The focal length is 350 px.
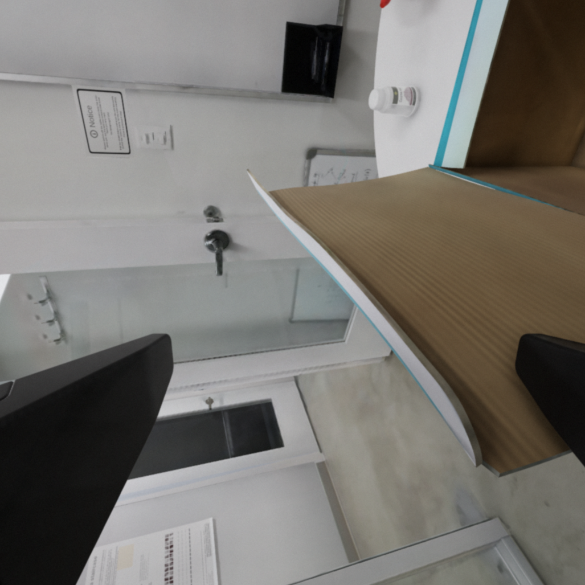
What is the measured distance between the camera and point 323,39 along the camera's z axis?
116.2cm

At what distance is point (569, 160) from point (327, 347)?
1.590 meters

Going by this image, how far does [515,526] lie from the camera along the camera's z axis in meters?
1.340

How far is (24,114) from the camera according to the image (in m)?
1.082

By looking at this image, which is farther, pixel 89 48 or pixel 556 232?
pixel 89 48

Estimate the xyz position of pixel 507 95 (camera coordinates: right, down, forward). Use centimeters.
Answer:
(17.4, -16.0, 28.0)

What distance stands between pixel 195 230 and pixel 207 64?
0.544 metres

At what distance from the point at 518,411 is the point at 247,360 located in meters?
1.727

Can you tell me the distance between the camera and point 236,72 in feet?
3.821

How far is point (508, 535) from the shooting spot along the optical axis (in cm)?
137.4

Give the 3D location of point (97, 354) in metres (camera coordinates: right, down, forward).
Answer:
(-0.038, 0.012, 0.068)

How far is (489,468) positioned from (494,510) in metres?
1.761

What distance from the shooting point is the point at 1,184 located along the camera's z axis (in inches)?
46.12

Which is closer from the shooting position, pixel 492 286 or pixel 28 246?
pixel 492 286

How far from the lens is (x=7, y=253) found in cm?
108.6

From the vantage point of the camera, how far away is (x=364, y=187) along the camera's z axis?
0.263 meters

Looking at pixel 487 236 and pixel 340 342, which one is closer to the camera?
pixel 487 236

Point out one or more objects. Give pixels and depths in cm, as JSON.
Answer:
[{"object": "white bottle", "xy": [410, 99], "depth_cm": 53.5}, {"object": "red utensil", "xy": [387, 0], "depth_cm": 44.8}]
